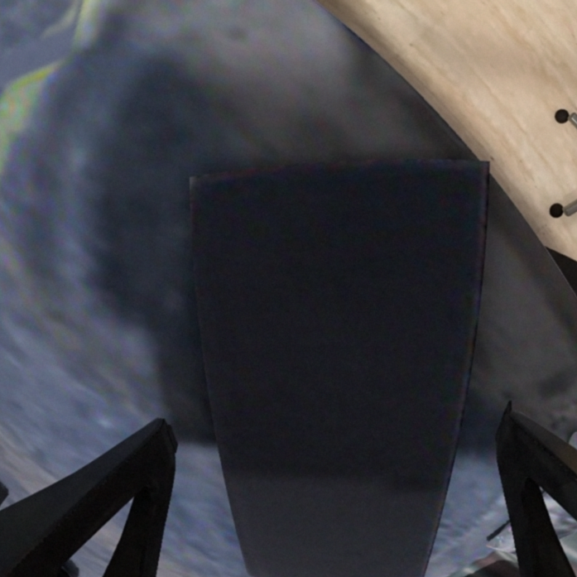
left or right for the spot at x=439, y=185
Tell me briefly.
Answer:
Right, judging by the image.
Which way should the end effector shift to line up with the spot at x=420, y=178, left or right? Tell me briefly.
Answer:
My answer: right.
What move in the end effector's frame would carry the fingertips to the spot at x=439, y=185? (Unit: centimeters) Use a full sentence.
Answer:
Move 2.0 centimetres to the right, 6.4 centimetres up and 0.5 centimetres forward.
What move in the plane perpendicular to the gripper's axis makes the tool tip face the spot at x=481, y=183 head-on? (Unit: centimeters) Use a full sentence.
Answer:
2.9 centimetres to the right and 6.5 centimetres up should do it.
